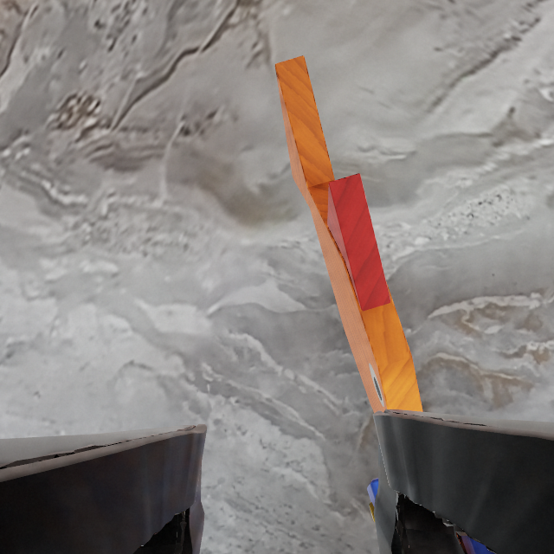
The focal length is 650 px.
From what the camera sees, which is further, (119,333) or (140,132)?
(140,132)

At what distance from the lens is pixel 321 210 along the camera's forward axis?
0.553 ft

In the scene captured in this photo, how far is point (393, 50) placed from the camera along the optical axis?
0.29 m

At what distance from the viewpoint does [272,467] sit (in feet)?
0.76

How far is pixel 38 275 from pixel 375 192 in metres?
0.14

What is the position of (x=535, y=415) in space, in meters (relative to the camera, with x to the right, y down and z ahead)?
(0.092, 0.049, 0.230)

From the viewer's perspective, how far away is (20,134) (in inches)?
11.54

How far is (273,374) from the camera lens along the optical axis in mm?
244

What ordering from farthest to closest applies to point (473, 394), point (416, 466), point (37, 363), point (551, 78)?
point (551, 78) → point (37, 363) → point (473, 394) → point (416, 466)

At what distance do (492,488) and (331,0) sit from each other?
0.964ft

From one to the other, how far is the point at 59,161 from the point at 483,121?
18.4cm

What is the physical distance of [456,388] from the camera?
236 mm

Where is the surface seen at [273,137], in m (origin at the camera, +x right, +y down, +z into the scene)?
(-0.001, -0.060, 0.279)

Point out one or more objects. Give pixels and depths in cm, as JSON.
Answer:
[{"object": "fish", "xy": [396, 391], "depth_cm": 14.7}]

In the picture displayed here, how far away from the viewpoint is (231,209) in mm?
270

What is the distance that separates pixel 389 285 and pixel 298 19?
136 mm

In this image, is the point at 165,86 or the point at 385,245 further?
the point at 165,86

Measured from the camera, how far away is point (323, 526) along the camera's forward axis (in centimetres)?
22.4
